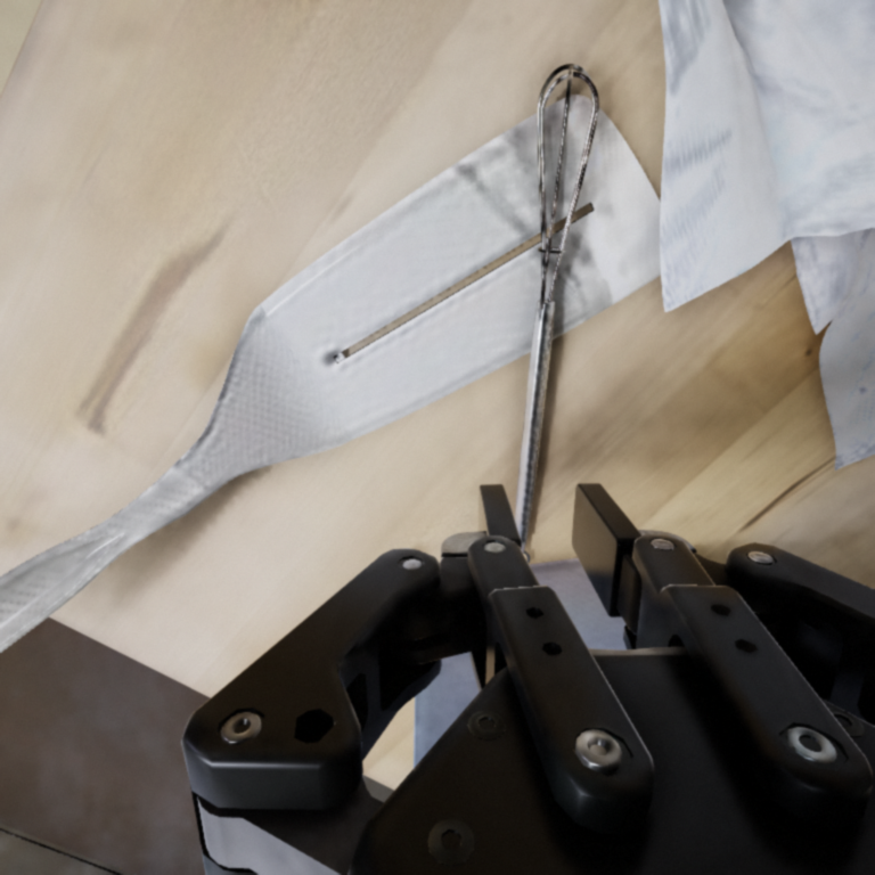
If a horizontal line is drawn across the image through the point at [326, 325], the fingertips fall below it.
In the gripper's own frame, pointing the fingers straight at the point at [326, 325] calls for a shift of 6.7 centimetres left and 5.2 centimetres up.
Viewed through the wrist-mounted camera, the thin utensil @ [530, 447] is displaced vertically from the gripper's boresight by 0.8 centimetres up.
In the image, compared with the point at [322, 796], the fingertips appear higher.
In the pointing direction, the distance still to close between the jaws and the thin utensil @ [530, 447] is 3.8 centimetres.
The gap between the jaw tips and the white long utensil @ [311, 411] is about 8.8 centimetres.
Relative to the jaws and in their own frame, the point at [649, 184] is 3.7 centimetres right, 9.6 centimetres up and 3.6 centimetres forward.
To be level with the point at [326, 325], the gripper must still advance 4.0 centimetres.
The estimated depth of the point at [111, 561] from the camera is 18.0 centimetres.
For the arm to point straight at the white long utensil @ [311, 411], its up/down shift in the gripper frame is 2.1 centimetres up.
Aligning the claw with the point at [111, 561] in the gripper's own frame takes 13.7 centimetres left and 2.0 centimetres down.
